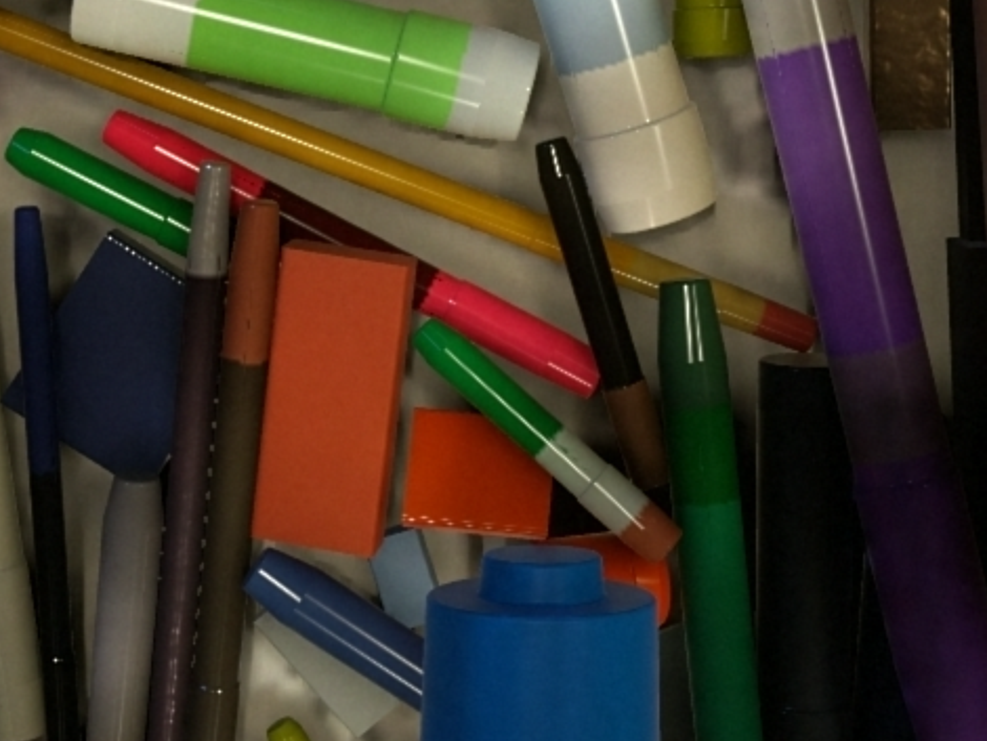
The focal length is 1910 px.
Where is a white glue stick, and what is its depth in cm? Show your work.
Position in the image: (618, 57)
Opposite edges: (558, 76), (671, 41)
Span in the image = √((671 − 558)² + (76 − 41)²) = 118 px
Physical span ≈ 2.0 cm
Depth = focal length × physical span / span in the image = 1910 × 2.0 / 118 = 32.4 cm
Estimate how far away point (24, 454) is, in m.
0.34
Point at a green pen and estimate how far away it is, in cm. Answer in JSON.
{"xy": [70, 166], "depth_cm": 33.0}
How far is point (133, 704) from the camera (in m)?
0.33
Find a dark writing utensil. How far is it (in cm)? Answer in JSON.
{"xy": [204, 261], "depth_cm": 32.2}
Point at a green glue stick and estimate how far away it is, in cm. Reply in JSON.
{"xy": [166, 9], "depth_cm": 31.7}
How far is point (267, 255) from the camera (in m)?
0.32
